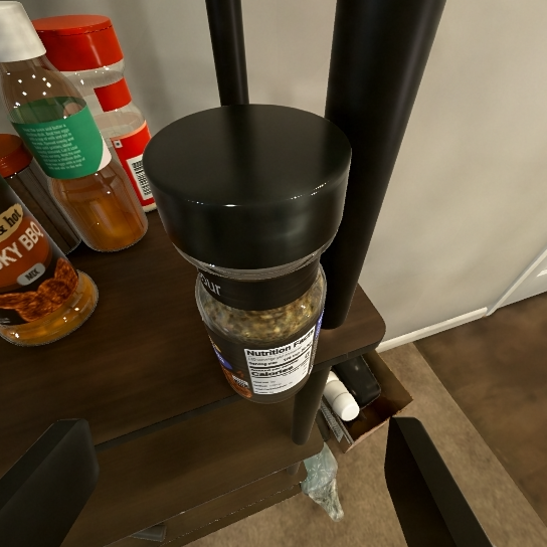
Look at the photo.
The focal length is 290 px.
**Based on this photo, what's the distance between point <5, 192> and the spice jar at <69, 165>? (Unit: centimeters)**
Straight line: 5.1 cm.

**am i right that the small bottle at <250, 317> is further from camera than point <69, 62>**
No.

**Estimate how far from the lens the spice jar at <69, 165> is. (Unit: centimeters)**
Maybe 18.2 cm.

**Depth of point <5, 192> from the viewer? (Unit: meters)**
Looks like 0.140 m.

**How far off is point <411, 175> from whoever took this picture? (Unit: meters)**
Roughly 0.640 m.

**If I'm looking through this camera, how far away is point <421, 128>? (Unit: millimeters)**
Roughly 560 mm from the viewpoint.

